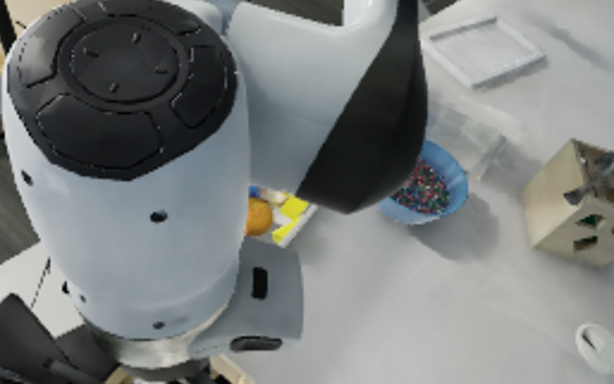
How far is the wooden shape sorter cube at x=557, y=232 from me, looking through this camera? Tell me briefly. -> Approximately 72.8 centimetres.
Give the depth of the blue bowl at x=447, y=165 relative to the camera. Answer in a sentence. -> I'd say 77.9 centimetres.
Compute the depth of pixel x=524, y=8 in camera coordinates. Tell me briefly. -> Close to 138.1 centimetres.
